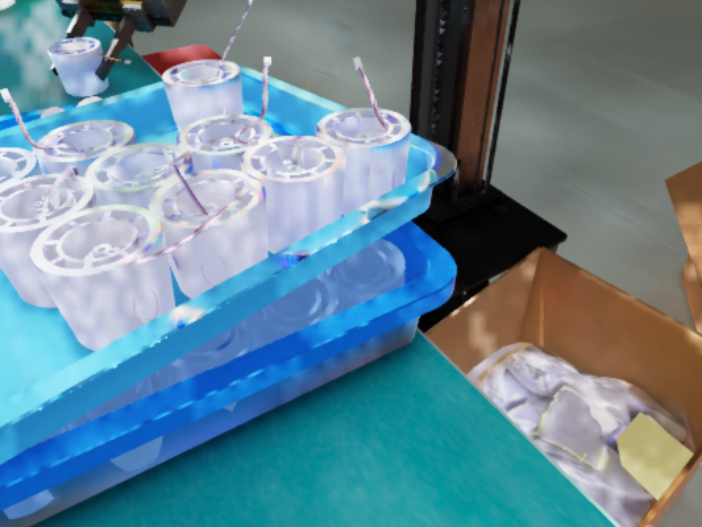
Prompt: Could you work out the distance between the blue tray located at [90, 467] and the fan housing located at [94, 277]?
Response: 0.097m

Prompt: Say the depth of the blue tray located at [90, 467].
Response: 0.285m

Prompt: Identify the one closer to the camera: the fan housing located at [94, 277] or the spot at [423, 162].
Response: the fan housing located at [94, 277]

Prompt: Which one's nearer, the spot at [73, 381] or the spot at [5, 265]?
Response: the spot at [73, 381]

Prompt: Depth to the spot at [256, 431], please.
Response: 0.365m

